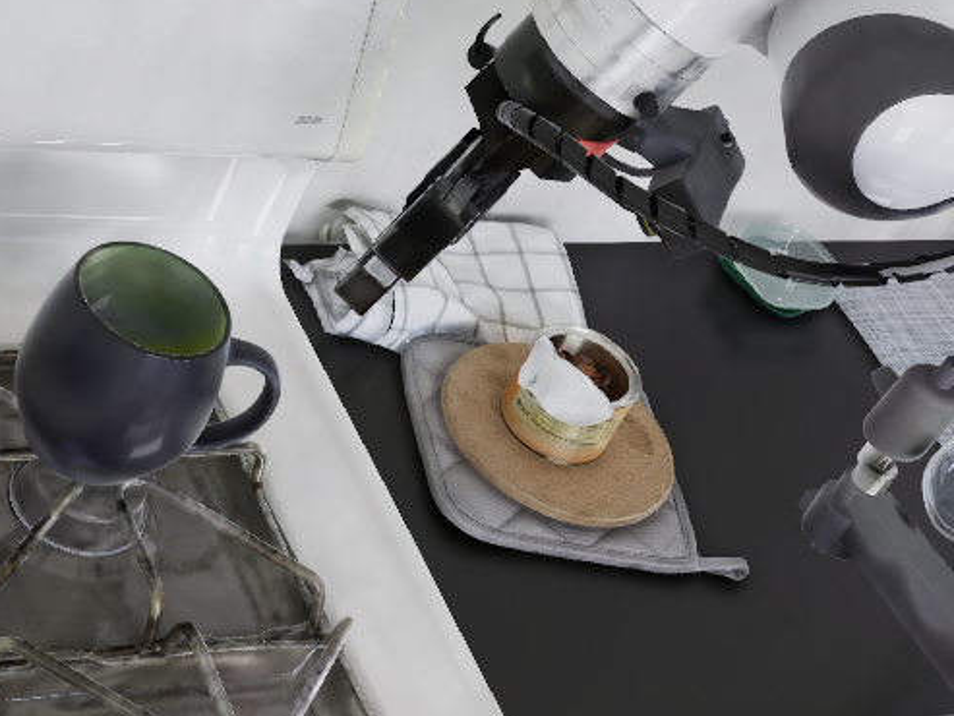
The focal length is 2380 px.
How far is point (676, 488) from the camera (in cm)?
177.0
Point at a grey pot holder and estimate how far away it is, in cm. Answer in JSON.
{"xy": [465, 488], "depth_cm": 167.8}
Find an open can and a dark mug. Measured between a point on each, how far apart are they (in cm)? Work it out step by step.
Open can: pixel (540, 395), depth ≈ 167.2 cm
Dark mug: pixel (138, 378), depth ≈ 120.3 cm
Gap across the image ≈ 24.4 cm
Depth gap = 167.2 - 120.3 = 46.9 cm
Distance = √(gap across the image² + depth gap²) = √(24.4² + 46.9²) = 52.9 cm
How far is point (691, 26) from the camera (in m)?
1.130
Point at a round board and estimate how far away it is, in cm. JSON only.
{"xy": [626, 473], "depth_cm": 174.2}
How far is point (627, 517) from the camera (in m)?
1.705
